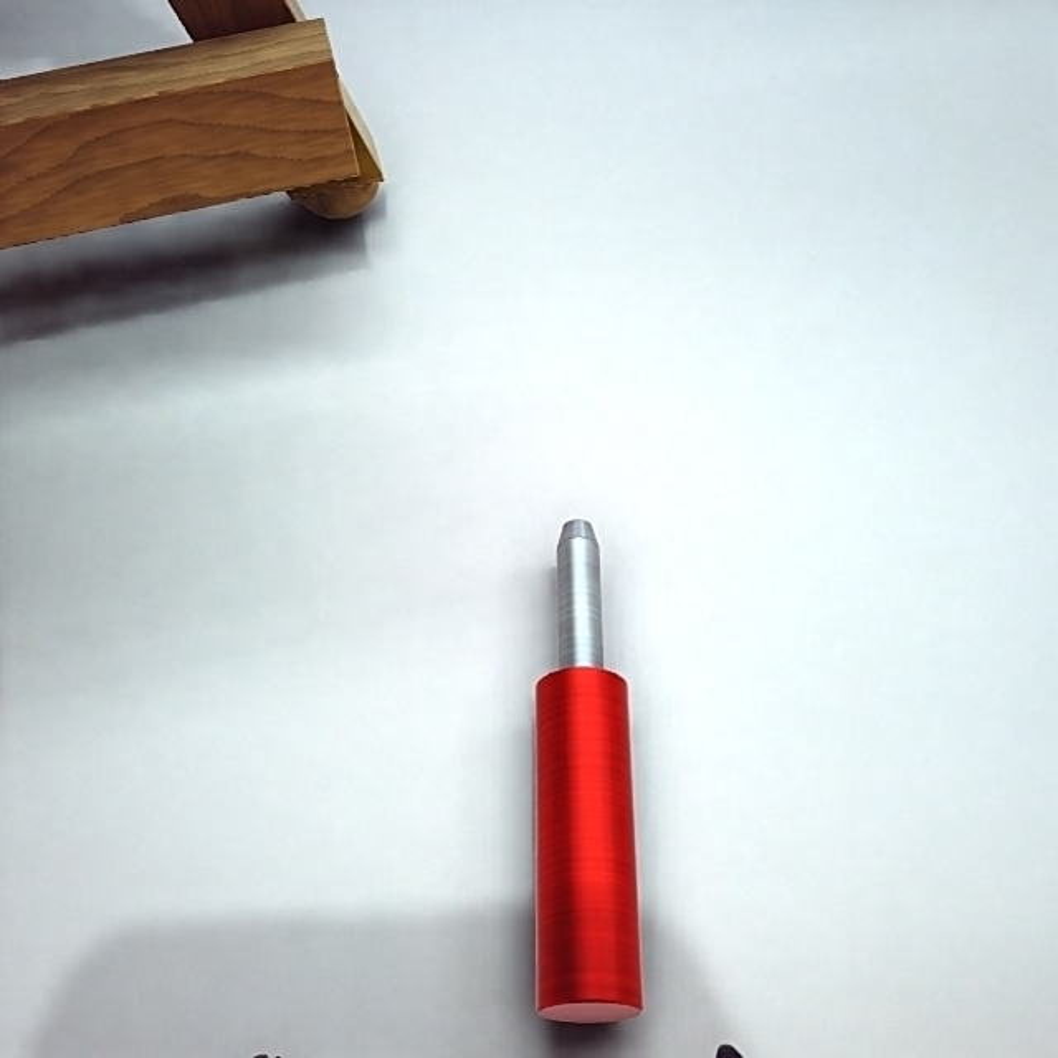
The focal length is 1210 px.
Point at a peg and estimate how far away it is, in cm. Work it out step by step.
Location: (569, 698)
Edge pixels: (589, 522), (589, 1023)
Span in the image = 1023 - 522 = 501 px
Real span: about 6.4 cm
Depth = focal length * real span / span in the image = 1210 * 6.4 / 501 = 15.5 cm
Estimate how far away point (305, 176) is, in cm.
18.2
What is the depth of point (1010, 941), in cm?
14.4
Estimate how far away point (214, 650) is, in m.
0.170
